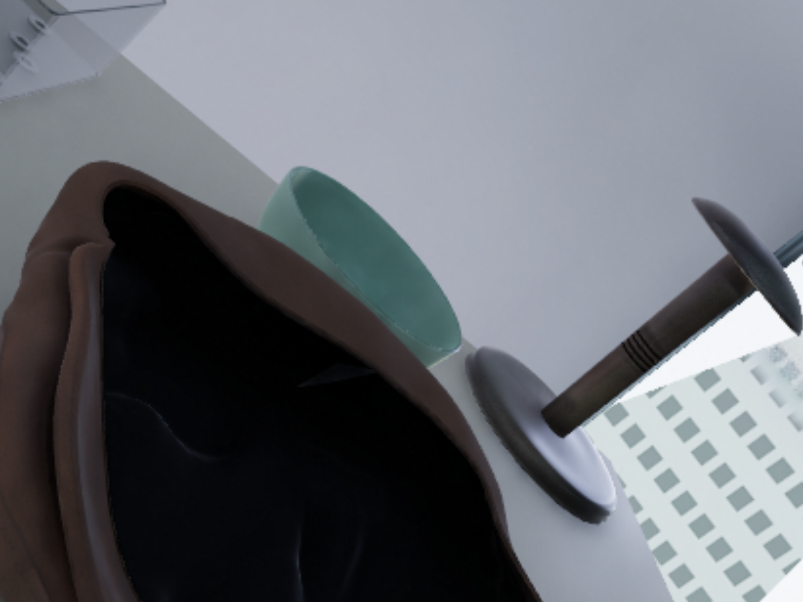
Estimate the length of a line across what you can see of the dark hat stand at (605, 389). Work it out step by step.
Real size: about 22.4 cm
Opposite edges: (511, 455), (781, 267)
Size in the image = sqrt((781 - 511)^2 + (455 - 267)^2) = 329 px
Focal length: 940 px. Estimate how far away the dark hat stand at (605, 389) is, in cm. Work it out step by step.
Distance from the camera = focal length * real size / size in the image = 940 * 22.4 / 329 = 64.0 cm
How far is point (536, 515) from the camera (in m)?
0.632
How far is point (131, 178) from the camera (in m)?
0.274
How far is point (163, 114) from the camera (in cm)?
57.5
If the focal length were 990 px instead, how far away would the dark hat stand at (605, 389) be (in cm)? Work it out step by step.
Distance from the camera = focal length * real size / size in the image = 990 * 22.4 / 329 = 67.4 cm
